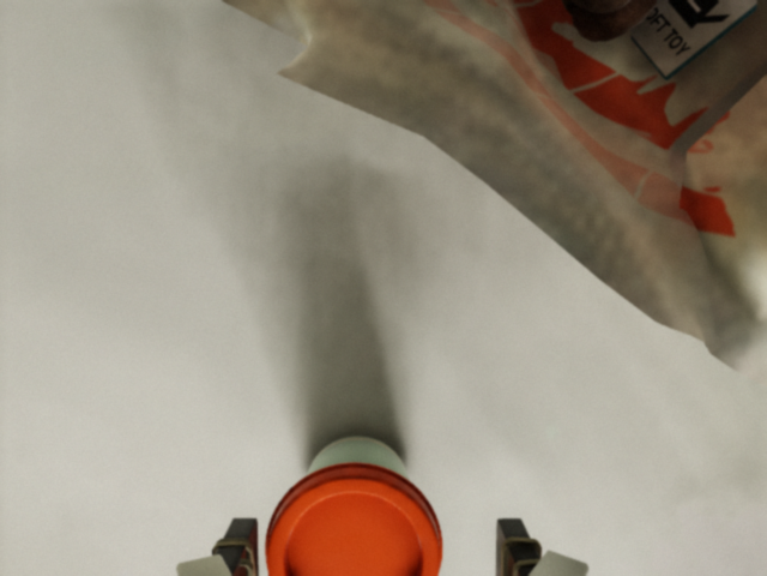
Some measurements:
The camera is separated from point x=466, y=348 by 24cm.
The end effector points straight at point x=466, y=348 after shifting 3cm right and 5cm up.
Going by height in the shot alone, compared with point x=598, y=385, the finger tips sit lower.
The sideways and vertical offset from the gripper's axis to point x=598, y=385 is 8cm right and 4cm up.
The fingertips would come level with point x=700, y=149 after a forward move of 2cm.
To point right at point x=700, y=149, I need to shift 10cm right and 12cm up.
